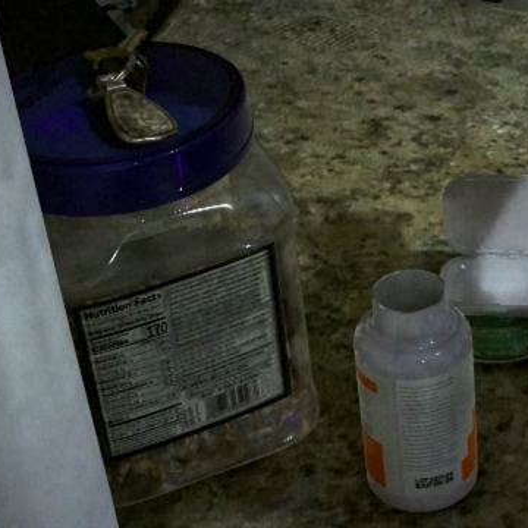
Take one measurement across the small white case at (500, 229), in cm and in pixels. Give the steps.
Physical size: about 7.3 cm
Endpoints: (498, 316), (502, 174)
Apparent size = sqrt((502 - 498)^2 + (316 - 174)^2) = 142 px
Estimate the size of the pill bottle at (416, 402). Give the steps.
Physical size: about 10.7 cm
Endpoints: (408, 270), (424, 511)
Apparent size = sqrt((424 - 408)^2 + (511 - 270)^2) = 242 px
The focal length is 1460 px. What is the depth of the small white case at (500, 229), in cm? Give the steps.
Depth = focal length * physical size / apparent size = 1460 * 7.3 / 142 = 75.1 cm
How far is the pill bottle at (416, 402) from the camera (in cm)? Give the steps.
Depth = focal length * physical size / apparent size = 1460 * 10.7 / 242 = 64.6 cm
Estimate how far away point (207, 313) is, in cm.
61.9
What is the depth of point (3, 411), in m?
0.463
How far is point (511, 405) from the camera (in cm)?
70.0
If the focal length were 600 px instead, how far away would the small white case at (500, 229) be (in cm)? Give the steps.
Depth = focal length * physical size / apparent size = 600 * 7.3 / 142 = 30.8 cm
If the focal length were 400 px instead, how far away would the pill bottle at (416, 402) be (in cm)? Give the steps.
Depth = focal length * physical size / apparent size = 400 * 10.7 / 242 = 17.7 cm
